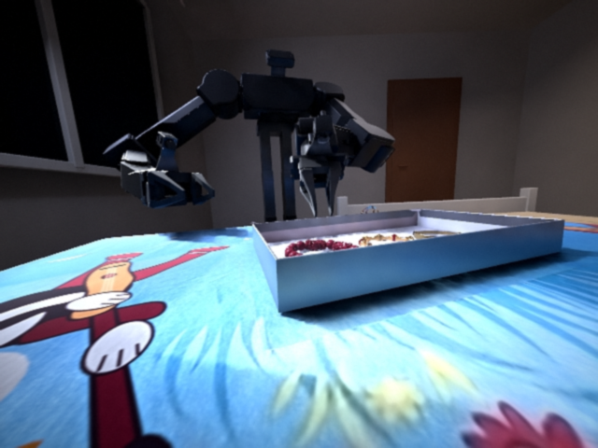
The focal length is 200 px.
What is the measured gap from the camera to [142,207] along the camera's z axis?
1538mm

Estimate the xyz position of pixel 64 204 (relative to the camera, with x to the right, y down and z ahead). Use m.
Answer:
(-1.168, -0.095, 1.015)

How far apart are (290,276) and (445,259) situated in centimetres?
12.9

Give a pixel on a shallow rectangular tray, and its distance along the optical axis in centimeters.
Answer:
(492, 244), 18.0 centimeters

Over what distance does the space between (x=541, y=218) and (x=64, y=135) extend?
1695 mm

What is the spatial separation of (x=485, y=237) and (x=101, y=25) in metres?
2.139

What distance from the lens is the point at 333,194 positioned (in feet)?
1.117

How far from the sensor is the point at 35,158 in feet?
2.902

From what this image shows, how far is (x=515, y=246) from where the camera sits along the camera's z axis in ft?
0.624

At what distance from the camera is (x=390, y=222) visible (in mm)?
360

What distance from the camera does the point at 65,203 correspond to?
1024mm

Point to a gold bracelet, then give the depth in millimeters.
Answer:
(379, 238), 278 millimeters

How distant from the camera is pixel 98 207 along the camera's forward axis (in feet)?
3.915

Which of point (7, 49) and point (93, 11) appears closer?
point (7, 49)

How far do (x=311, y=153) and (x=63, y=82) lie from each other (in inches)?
57.60

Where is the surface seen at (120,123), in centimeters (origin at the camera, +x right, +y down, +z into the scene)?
(-118.9, -66.8, 135.8)

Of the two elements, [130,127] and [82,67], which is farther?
[130,127]

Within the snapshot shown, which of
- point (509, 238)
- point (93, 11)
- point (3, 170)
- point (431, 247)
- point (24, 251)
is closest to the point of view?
point (431, 247)

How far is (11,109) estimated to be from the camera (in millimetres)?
833
